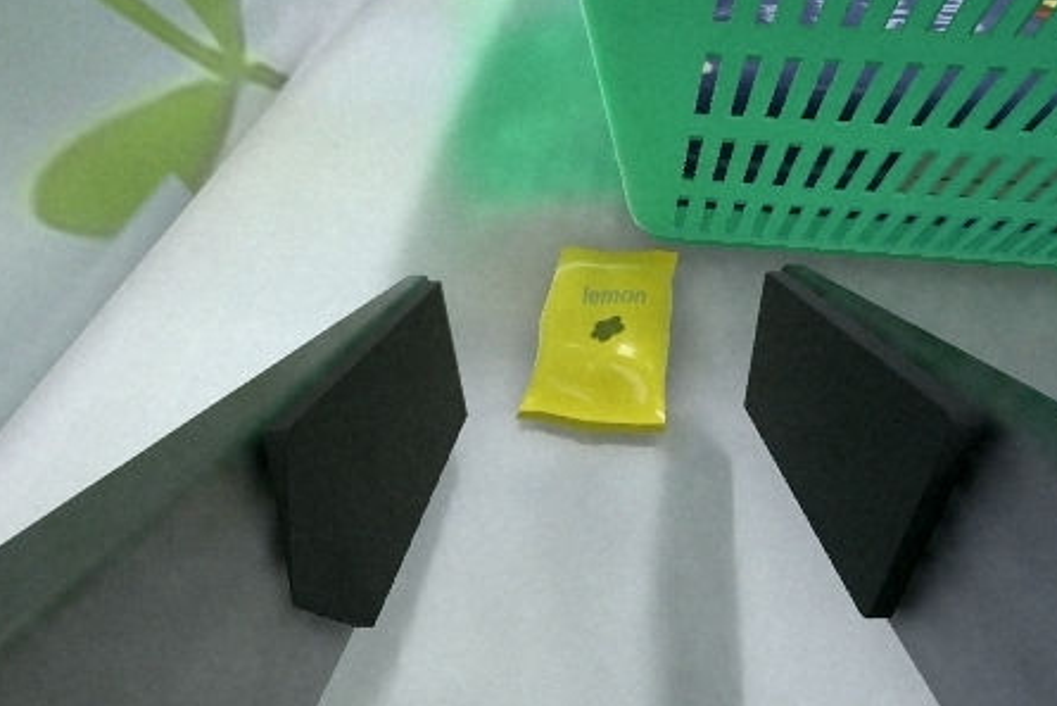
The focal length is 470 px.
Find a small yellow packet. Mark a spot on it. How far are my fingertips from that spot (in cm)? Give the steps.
Where the fingertips would meet: at (606, 344), depth ≈ 9.2 cm
Small yellow packet: at (623, 376), depth ≈ 11.3 cm
Forward = object depth - fingertip depth = 11.3 - 9.2 = 2.1 cm
Right of the fingertips ≈ 0.5 cm
Down from the fingertips ≈ 0.4 cm
Straight-line distance = √(forward² + right² + down²) = √(2.1² + 0.5² + 0.4²) = 2.2 cm
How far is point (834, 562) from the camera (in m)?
0.061
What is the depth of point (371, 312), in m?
0.066
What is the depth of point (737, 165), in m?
0.114
